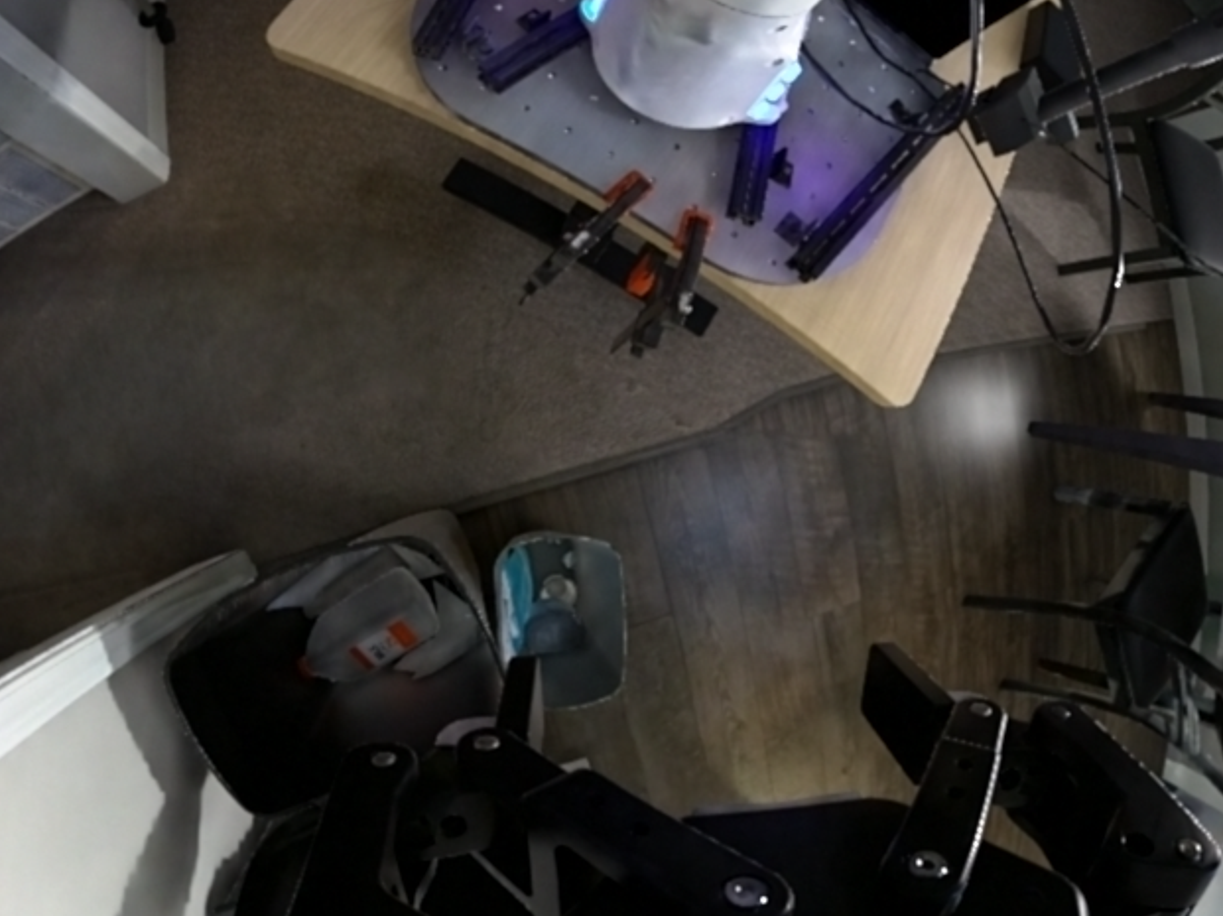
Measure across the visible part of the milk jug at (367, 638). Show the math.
Real size: about 12.0 cm
Edges: (344, 600), (383, 663)
Size in the image = sqrt((383 - 344)^2 + (663 - 600)^2) = 74 px
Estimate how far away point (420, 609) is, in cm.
93.9
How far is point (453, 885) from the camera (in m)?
0.559
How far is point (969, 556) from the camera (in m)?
1.456
